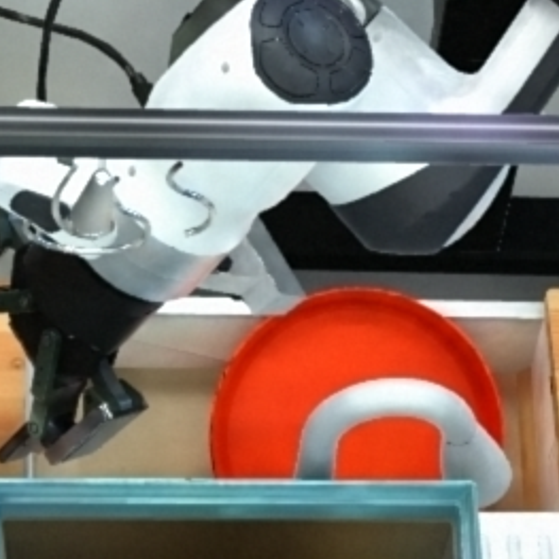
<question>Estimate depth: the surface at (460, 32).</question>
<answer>roughly 6.6 feet</answer>
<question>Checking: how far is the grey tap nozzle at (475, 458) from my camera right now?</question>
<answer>roughly 4.7 feet</answer>
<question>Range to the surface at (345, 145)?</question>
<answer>roughly 3.7 feet</answer>
